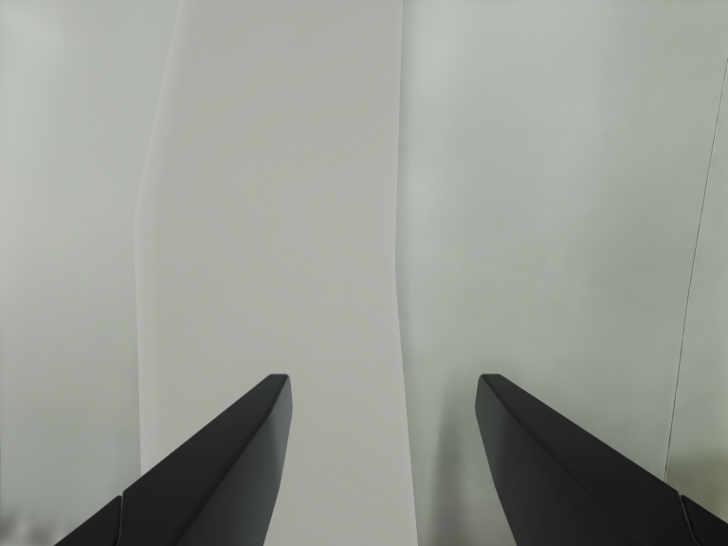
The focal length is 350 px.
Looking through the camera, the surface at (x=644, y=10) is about 10.7 cm away.
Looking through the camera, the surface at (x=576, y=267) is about 9.7 cm away.
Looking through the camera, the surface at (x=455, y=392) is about 9.3 cm away.
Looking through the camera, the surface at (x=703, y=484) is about 9.0 cm away.
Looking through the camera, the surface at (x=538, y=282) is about 9.7 cm away.
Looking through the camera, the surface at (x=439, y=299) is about 9.6 cm away.
